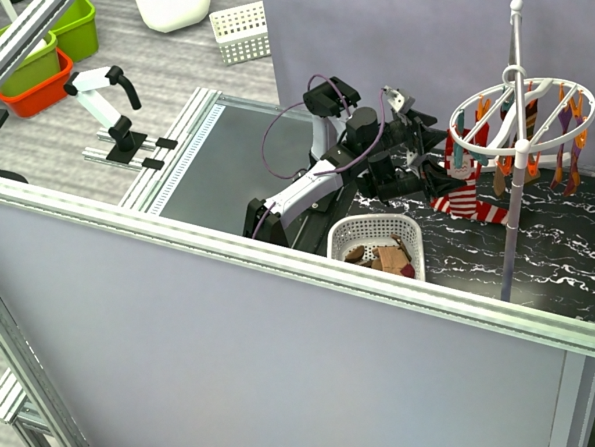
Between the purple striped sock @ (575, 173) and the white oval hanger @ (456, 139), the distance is 0.4 m.
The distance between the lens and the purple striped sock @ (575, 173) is 2.3 m.
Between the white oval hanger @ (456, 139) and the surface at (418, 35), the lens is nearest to the white oval hanger @ (456, 139).
